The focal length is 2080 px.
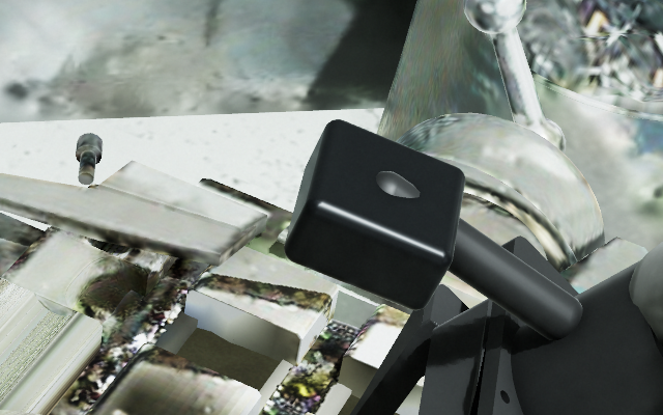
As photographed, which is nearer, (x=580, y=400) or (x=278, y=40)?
(x=580, y=400)

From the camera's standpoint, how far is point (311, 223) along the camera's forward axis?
0.543 metres

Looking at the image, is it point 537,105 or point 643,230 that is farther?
point 643,230

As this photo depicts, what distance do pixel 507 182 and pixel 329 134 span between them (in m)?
0.340

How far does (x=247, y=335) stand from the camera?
0.749 metres

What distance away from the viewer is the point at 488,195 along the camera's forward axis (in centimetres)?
86.3

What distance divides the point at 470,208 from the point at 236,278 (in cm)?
10.9

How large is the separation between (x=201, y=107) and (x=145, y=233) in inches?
72.32

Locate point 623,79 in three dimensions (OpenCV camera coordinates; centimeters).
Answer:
(27.8, -12.2, 198.0)

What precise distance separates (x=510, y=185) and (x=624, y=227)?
115.8cm

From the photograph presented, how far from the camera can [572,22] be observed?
6.638 feet

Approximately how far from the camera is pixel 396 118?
2296 millimetres

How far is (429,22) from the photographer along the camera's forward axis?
2231mm

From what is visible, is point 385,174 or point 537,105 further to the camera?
point 537,105

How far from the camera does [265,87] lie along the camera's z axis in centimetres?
259.1

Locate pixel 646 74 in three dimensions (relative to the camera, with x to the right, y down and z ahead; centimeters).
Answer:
(30.4, -12.8, 200.6)

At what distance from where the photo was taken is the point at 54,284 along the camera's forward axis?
0.738 metres
